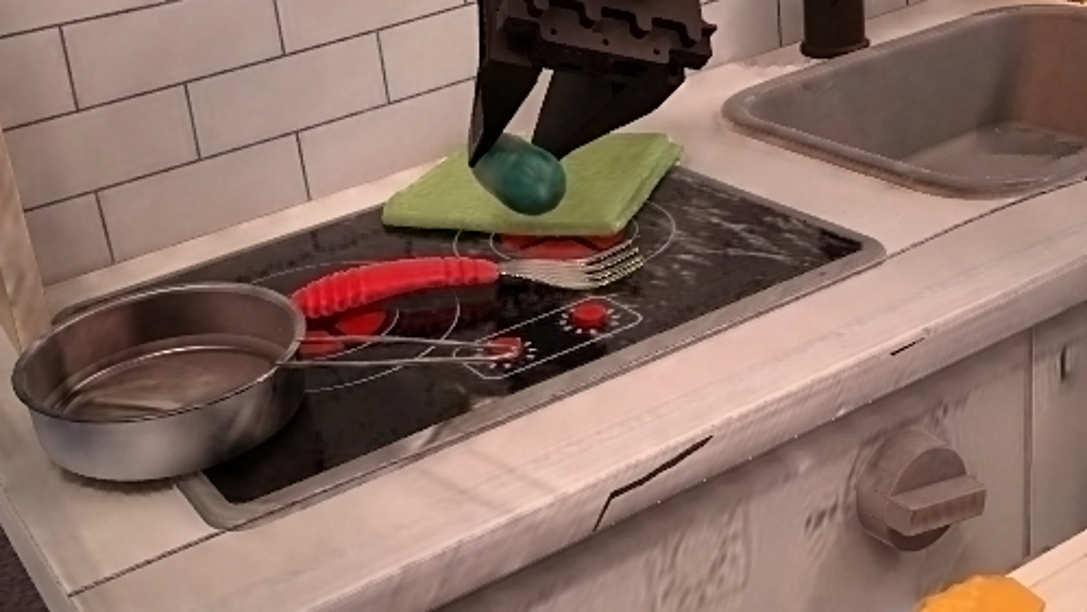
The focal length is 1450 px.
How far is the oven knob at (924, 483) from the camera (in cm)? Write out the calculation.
Real size ≈ 4.2 cm
Opposite edges: (866, 531), (960, 455)
Apparent size = √((960 - 866)² + (531 - 455)²) = 121 px
Distance = focal length · real size / apparent size = 1450 · 4.2 / 121 = 50.3 cm
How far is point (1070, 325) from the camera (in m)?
0.55
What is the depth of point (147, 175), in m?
0.64
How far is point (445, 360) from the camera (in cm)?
44.0
